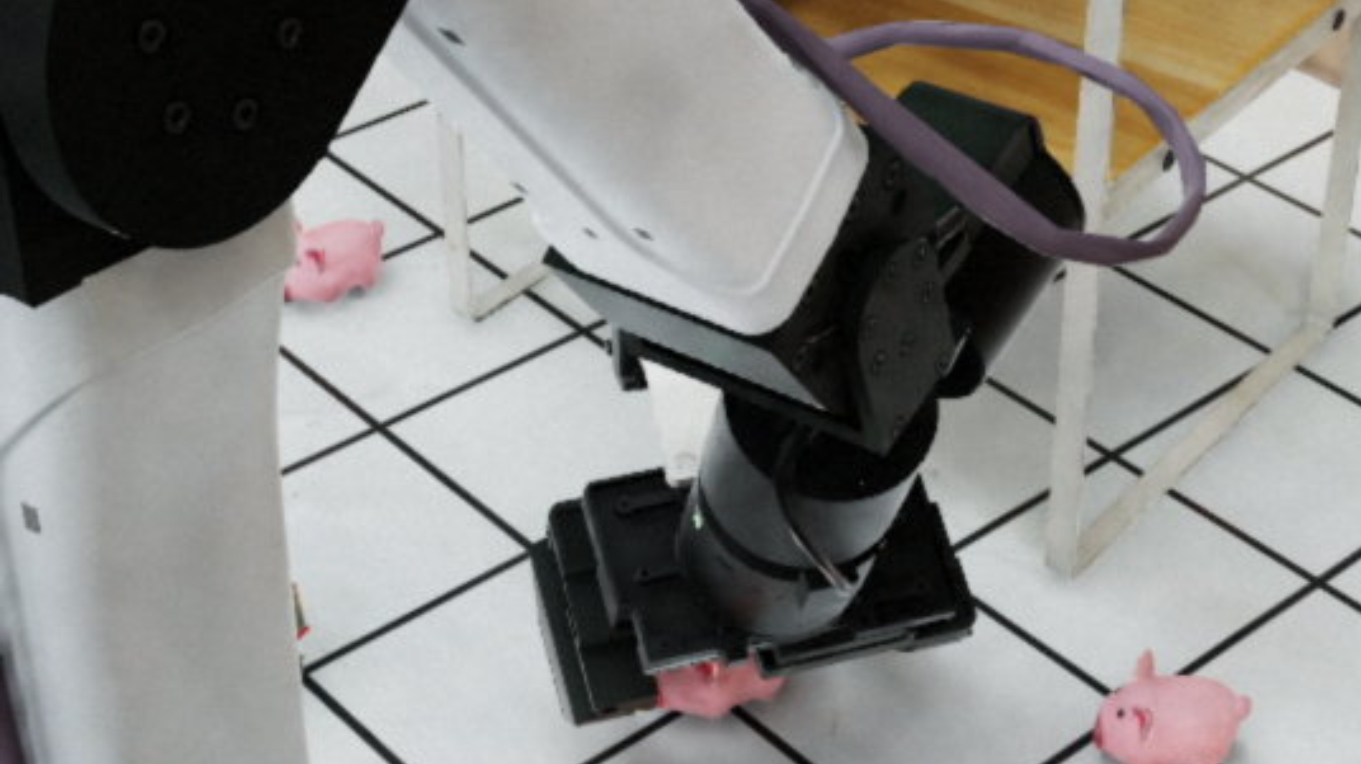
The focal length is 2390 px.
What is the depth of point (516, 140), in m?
0.46
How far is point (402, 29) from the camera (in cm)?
42.2
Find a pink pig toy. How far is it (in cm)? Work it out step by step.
Pixel: (1126, 722)
Edges: (1112, 690), (1228, 752)
Span in the image = √((1228 - 1112)² + (752 - 690)²) = 132 px
Real span ≈ 4.2 cm
Depth = focal length × real span / span in the image = 2390 × 4.2 / 132 = 76.0 cm
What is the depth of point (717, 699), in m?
0.79
